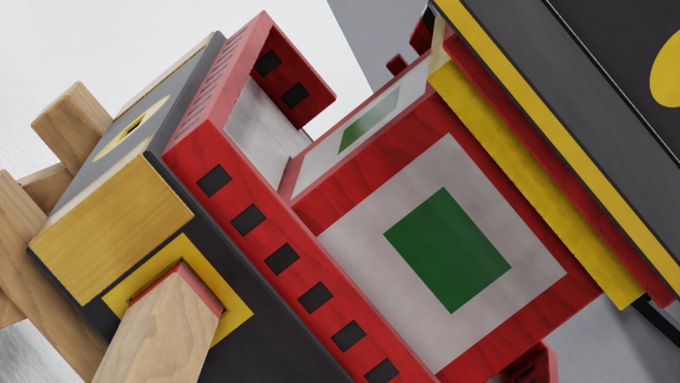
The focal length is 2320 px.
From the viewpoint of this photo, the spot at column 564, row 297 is 18.7 inches away.
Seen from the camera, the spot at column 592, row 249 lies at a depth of 18.4 inches.
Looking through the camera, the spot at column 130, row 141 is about 18.7 inches away.
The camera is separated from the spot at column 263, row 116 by 20.9 inches.
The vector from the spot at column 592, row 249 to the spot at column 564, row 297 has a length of 0.5 inches.
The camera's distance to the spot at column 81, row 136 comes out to 21.1 inches.
